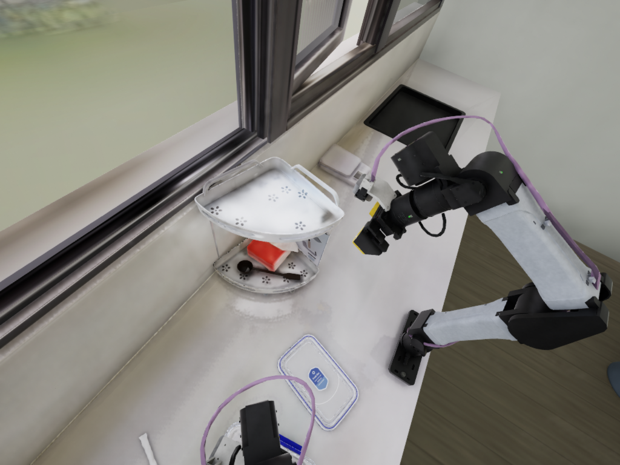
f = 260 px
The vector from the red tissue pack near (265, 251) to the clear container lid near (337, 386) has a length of 404mm.
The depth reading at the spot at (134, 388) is 588mm.
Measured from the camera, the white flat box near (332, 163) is 1103mm away.
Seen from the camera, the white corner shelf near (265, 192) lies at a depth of 598mm.
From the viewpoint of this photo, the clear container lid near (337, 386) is 649mm away.
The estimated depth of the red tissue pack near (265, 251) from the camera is 769mm.
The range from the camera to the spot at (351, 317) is 768mm.
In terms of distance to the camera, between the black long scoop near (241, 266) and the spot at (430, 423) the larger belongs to the spot at (430, 423).
